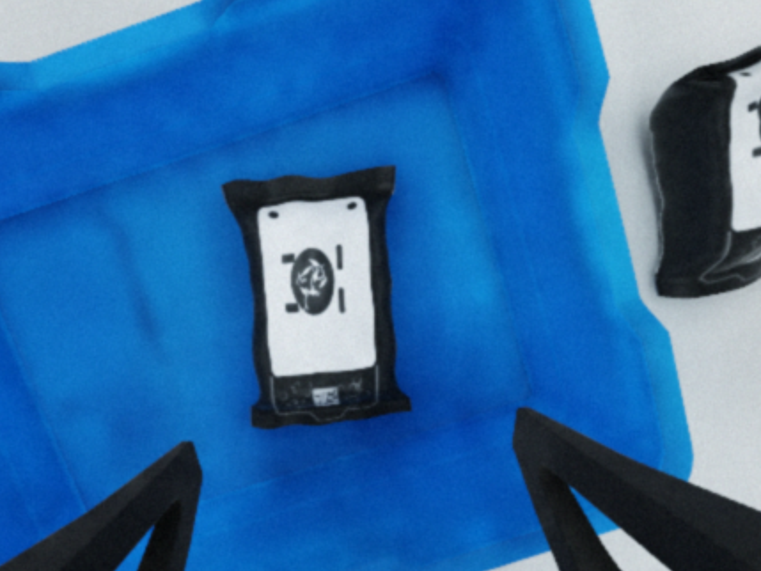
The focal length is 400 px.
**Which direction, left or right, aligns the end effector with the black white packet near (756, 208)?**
right

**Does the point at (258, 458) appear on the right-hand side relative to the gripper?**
no

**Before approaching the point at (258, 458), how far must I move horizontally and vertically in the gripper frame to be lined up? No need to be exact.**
left 5 cm / down 10 cm

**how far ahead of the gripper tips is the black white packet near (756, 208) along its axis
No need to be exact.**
~10 cm

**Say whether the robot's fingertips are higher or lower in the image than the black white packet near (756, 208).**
lower

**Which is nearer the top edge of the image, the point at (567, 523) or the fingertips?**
the fingertips

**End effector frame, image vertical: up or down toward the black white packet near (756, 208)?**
up

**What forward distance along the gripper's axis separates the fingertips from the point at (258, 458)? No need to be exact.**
~9 cm

